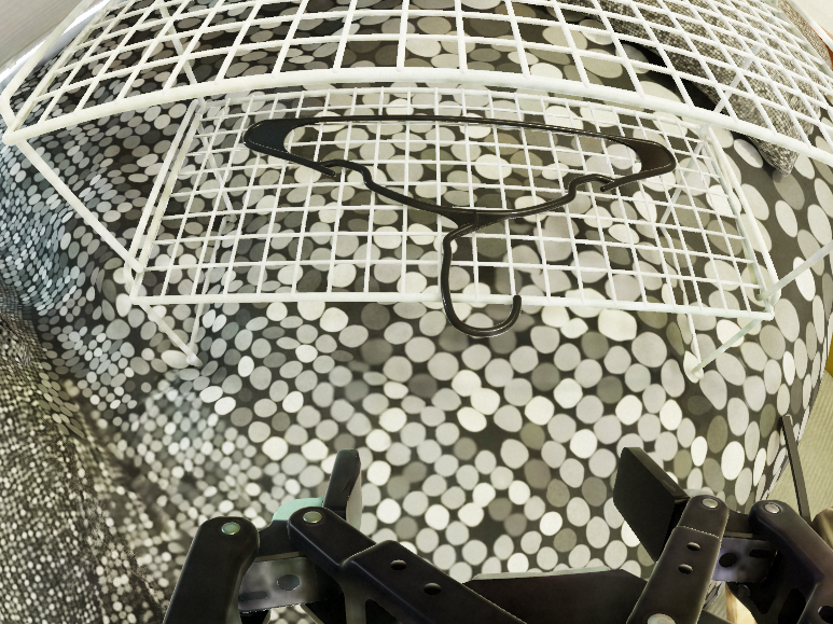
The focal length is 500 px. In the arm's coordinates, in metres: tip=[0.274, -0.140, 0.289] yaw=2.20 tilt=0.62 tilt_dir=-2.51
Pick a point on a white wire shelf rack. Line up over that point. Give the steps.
White wire shelf rack: at (583, 86)
Where the gripper would land: (430, 508)
Offset right in the image ≈ 0.047 m
Offset up in the image ≈ 0.150 m
Image right, in the arm's axes = (cos(yaw), sin(yaw)) = (cos(2.20), sin(2.20)) = (-0.589, 0.808)
Image up, in the arm's axes = (-sin(yaw), cos(yaw)) = (-0.808, -0.589)
Move = offset right · image right + offset up · image up = 0.047 · (-0.589, 0.808) + 0.150 · (-0.808, -0.589) = (-0.149, -0.050) m
Target = tip + move = (0.274, -0.140) + (-0.149, -0.050) = (0.125, -0.190) m
Distance to move = √((-0.149)² + (-0.050)²) = 0.157 m
Lined up before moving (within 0.02 m)? 0.157 ≥ 0.02, so no
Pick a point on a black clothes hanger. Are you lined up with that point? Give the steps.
Black clothes hanger: at (263, 140)
Where the gripper would land: (430, 508)
Offset right in the image ≈ -0.157 m
Offset up in the image ≈ 0.307 m
Image right, in the arm's axes = (cos(yaw), sin(yaw)) = (cos(2.20), sin(2.20)) = (-0.589, 0.808)
Image up, in the arm's axes = (-sin(yaw), cos(yaw)) = (-0.808, -0.589)
Move = offset right · image right + offset up · image up = -0.157 · (-0.589, 0.808) + 0.307 · (-0.808, -0.589) = (-0.156, -0.308) m
Target = tip + move = (0.274, -0.140) + (-0.156, -0.308) = (0.118, -0.448) m
Distance to move = √((-0.156)² + (-0.308)²) = 0.345 m
Lined up (within 0.02 m)? 0.345 ≥ 0.02, so no
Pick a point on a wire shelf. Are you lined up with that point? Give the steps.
Wire shelf: at (151, 301)
Where the gripper would land: (430, 508)
Offset right in the image ≈ -0.227 m
Offset up in the image ≈ 0.142 m
Image right, in the arm's axes = (cos(yaw), sin(yaw)) = (cos(2.20), sin(2.20)) = (-0.589, 0.808)
Image up, in the arm's axes = (-sin(yaw), cos(yaw)) = (-0.808, -0.589)
Move = offset right · image right + offset up · image up = -0.227 · (-0.589, 0.808) + 0.142 · (-0.808, -0.589) = (0.019, -0.267) m
Target = tip + move = (0.274, -0.140) + (0.019, -0.267) = (0.293, -0.407) m
Distance to move = √(0.019² + (-0.267)²) = 0.268 m
Lined up (within 0.02 m)? 0.268 ≥ 0.02, so no
